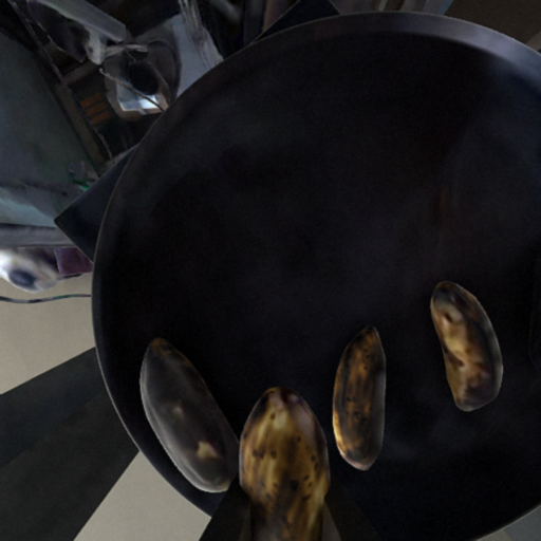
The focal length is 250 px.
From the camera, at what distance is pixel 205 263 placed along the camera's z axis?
0.475ft

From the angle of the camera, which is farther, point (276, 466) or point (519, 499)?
point (519, 499)

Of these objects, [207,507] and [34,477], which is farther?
[34,477]

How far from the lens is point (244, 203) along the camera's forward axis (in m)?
0.14

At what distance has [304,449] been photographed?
0.241ft

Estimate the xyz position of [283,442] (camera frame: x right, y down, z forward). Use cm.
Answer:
(0.4, 5.1, 7.3)

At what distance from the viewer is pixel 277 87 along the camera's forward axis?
4.98 inches

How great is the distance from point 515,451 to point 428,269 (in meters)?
0.12

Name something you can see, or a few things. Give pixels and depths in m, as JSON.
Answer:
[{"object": "speckled elongated food", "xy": [290, 509], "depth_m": 0.071}, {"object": "curved elongated food", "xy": [449, 304], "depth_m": 0.128}, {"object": "elongated brown food", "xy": [364, 386], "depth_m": 0.127}, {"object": "elongated grey food", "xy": [170, 399], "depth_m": 0.128}]

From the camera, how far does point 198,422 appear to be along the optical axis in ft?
0.43

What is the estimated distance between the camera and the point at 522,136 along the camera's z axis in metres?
0.13

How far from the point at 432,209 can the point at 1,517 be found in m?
0.41

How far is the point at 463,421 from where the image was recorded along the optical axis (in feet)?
0.50

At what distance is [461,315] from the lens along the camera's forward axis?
12.5 cm

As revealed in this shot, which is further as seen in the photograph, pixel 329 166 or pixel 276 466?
pixel 329 166

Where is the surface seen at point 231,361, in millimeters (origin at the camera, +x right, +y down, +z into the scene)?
(-24, 56, 152)

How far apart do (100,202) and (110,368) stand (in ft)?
0.34
